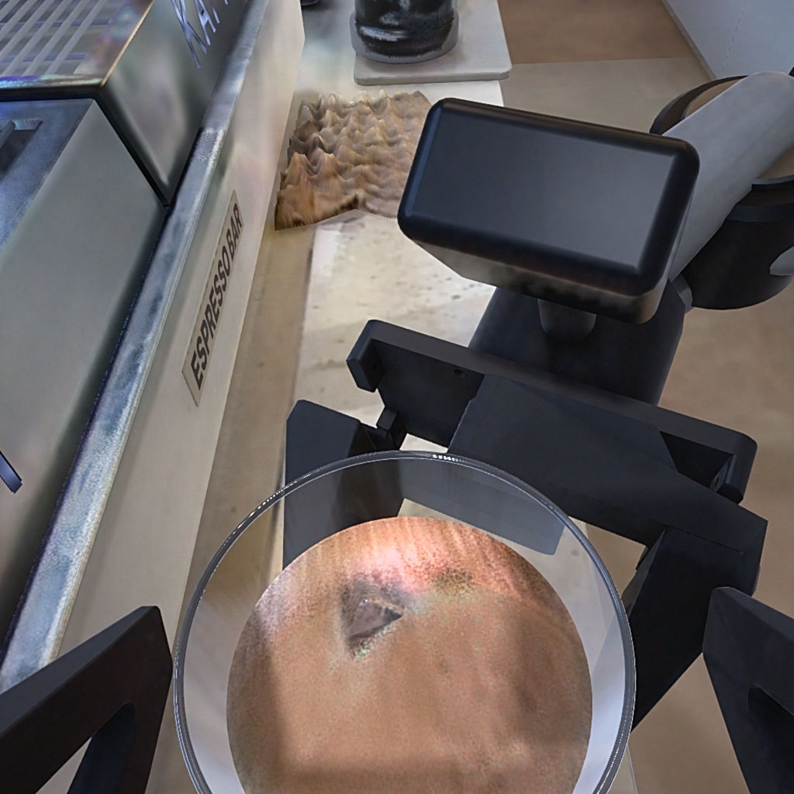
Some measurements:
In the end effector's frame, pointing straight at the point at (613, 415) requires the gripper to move up.
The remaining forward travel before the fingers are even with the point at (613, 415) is 0.056 m.
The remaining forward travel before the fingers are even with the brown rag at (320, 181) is 0.391 m.
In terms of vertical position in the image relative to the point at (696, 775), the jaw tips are further up.
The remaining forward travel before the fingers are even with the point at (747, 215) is 0.107 m.
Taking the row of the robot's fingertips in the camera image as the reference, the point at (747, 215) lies above it.
